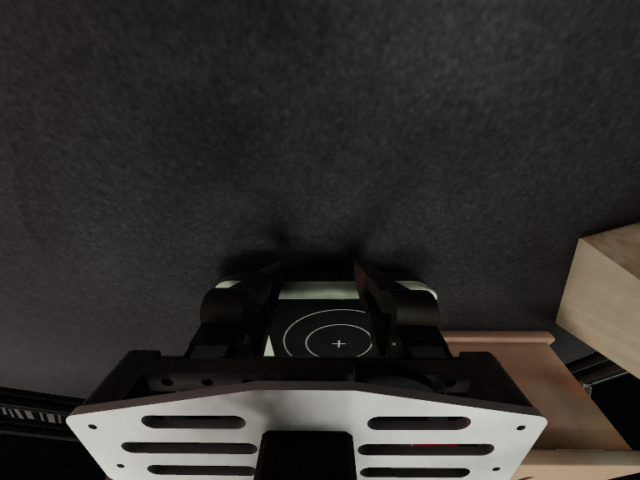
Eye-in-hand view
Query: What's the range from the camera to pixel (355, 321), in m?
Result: 0.194 metres
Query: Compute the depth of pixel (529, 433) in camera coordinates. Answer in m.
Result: 0.077 metres
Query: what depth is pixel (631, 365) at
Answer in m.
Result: 0.176 metres
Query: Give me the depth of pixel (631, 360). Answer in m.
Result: 0.175 metres
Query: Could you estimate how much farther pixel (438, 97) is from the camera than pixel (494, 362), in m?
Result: 0.035 metres
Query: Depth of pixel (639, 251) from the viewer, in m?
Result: 0.159 metres
